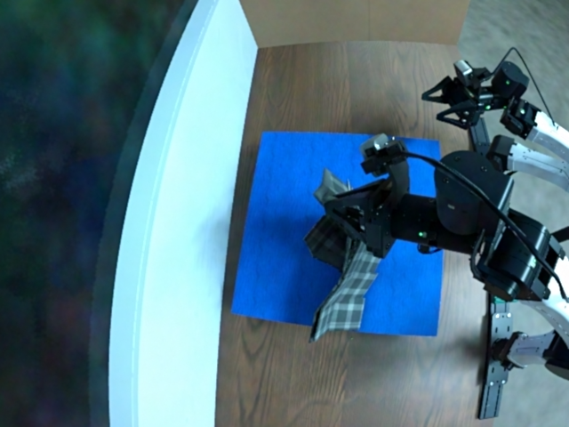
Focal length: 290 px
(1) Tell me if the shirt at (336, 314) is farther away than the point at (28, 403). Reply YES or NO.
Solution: YES.
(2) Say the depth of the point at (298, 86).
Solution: ~97.3 cm.
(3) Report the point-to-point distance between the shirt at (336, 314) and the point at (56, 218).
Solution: ~54.6 cm.
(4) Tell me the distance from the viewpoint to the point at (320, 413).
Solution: ~66.0 cm.
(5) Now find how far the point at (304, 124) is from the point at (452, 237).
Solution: ~72.7 cm.
